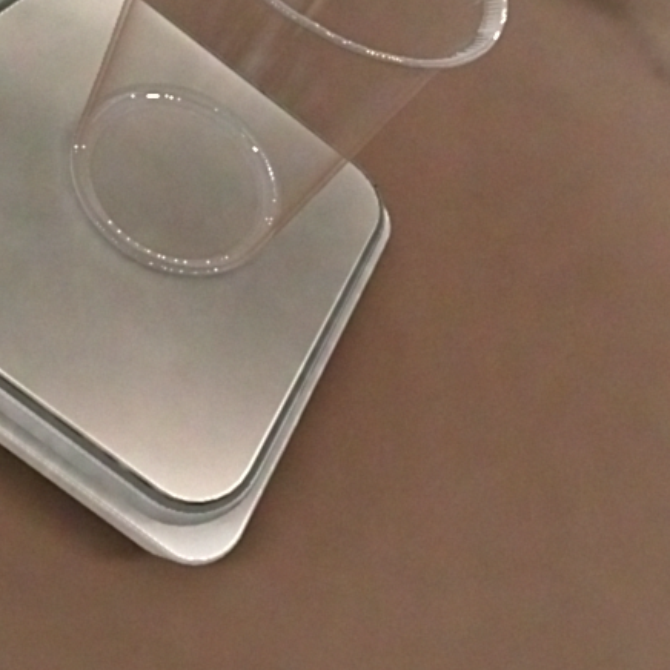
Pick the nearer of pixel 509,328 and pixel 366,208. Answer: Pixel 366,208
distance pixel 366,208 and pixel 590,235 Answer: Roughly 174 millimeters
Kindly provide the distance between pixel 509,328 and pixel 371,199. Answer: Roughly 102 millimeters
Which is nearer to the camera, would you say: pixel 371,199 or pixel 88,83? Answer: Pixel 88,83
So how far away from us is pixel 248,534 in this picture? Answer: Roughly 215 millimeters
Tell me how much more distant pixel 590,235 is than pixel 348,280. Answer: Roughly 144 millimeters
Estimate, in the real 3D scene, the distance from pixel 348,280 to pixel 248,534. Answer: Roughly 83 millimeters
